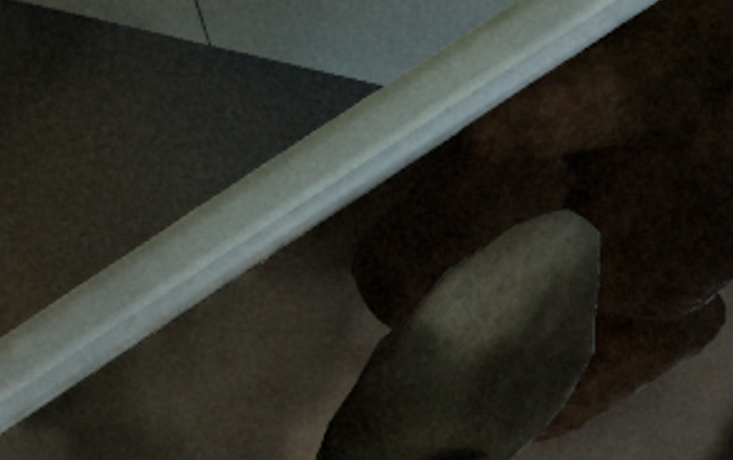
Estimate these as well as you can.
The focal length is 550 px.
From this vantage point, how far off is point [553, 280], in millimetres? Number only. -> 111
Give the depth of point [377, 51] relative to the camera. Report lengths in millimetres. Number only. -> 1113
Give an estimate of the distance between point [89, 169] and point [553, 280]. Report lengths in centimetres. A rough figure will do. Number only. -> 130
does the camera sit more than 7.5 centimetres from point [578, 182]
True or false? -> true
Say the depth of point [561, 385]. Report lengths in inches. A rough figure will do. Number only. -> 5
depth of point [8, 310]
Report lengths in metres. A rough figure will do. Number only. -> 1.16
